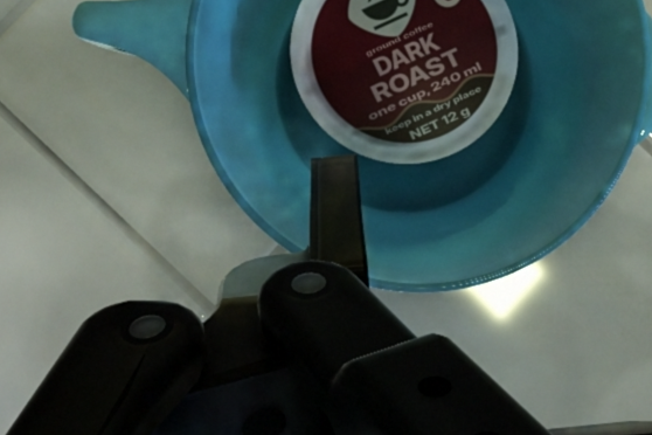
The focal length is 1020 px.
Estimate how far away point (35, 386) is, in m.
0.269
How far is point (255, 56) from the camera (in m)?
0.251
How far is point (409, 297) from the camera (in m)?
0.272
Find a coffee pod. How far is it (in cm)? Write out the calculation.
Location: (438, 41)
Opposite edges: (289, 51), (517, 51)
Size in the image = 517 - 289 = 228 px
True size ~ 5.0 cm
Depth = focal length * true size / size in the image = 1020 * 5.0 / 228 = 22.4 cm
